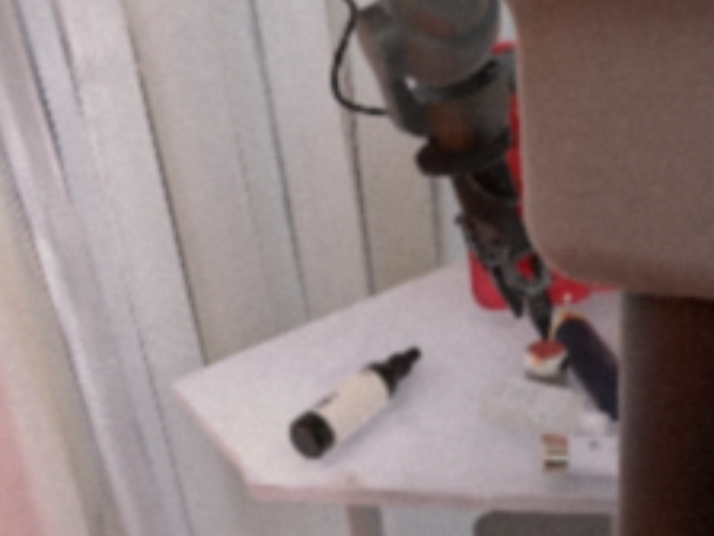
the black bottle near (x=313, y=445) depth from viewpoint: 74.9 cm
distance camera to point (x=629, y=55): 36.0 cm
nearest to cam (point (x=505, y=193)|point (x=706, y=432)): point (x=706, y=432)
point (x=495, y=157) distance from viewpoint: 65.9 cm
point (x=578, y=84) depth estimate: 37.8 cm
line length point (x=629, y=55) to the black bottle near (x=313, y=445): 48.1 cm
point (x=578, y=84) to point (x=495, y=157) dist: 28.1 cm
